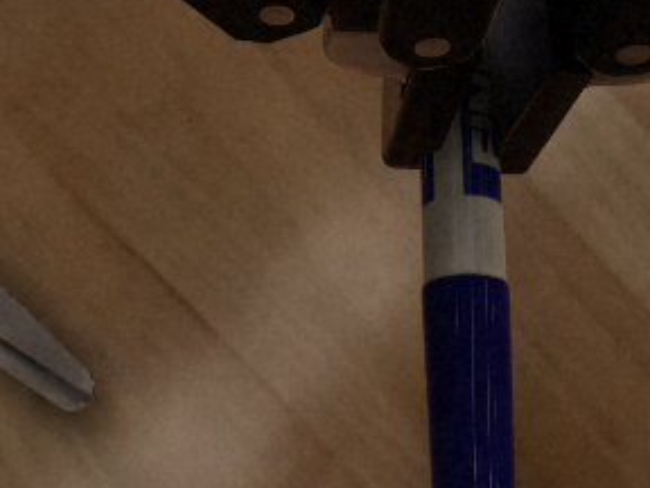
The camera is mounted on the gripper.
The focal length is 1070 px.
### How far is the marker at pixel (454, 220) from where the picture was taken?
15.5 centimeters

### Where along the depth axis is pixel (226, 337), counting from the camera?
21.5 centimeters

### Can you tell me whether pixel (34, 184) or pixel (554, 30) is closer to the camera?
Pixel (554, 30)

